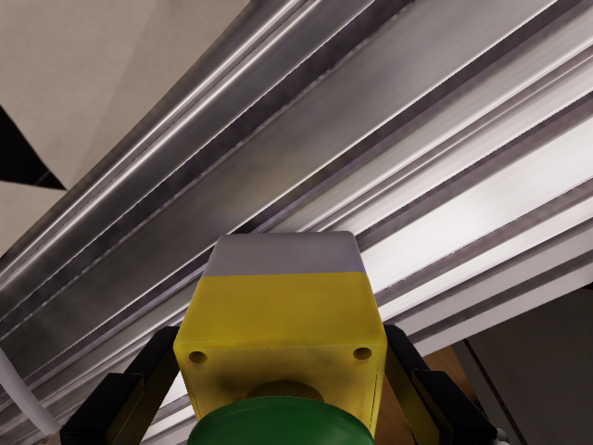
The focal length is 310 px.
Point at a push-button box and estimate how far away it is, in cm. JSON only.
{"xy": [283, 303], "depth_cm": 11.3}
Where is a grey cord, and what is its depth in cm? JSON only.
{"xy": [22, 395], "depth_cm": 18.6}
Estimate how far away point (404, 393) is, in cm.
10.5
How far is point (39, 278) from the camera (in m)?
0.174
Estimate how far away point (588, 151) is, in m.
0.139
